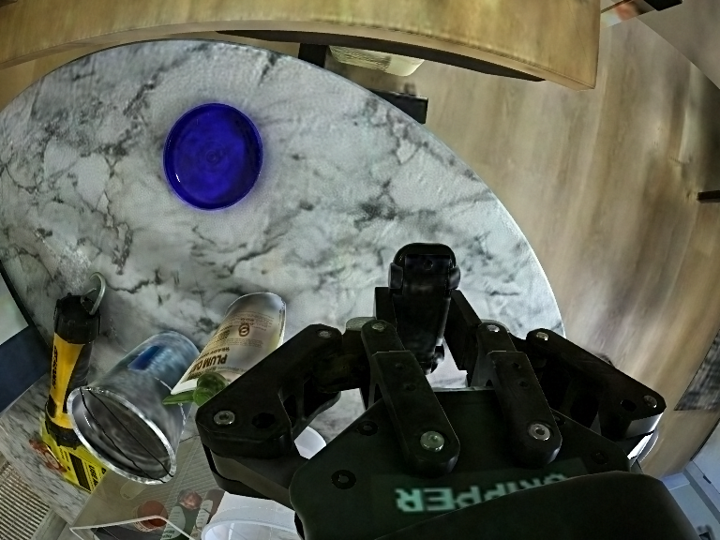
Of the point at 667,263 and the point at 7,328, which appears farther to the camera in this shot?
the point at 667,263

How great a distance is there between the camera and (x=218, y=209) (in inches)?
10.51

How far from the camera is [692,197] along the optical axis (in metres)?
0.988

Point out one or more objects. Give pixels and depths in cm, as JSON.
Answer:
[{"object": "blue round lid", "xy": [232, 157], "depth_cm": 25.9}, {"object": "grey tumbler", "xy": [153, 432], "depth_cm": 19.6}]

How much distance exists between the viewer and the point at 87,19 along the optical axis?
166 millimetres

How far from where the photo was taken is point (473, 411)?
84 mm

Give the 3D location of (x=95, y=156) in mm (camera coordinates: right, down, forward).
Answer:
(-245, -105, 254)

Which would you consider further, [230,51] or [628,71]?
[628,71]

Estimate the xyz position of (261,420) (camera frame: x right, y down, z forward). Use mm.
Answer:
(-24, 36, 78)

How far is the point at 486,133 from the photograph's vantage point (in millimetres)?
933

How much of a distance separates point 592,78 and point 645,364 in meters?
1.663

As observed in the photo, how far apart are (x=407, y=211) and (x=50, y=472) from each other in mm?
762

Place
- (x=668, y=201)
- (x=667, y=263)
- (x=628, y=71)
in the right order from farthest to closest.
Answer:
1. (x=667, y=263)
2. (x=668, y=201)
3. (x=628, y=71)

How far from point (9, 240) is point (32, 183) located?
0.089 m

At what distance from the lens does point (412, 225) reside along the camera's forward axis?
0.283m

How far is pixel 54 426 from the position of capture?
0.915ft

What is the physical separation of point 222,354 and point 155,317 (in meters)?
0.135

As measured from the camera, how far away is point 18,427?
375 millimetres
